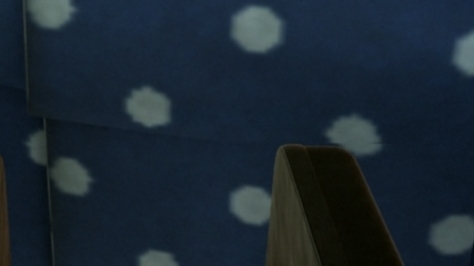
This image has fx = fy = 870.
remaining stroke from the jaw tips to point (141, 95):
7 cm
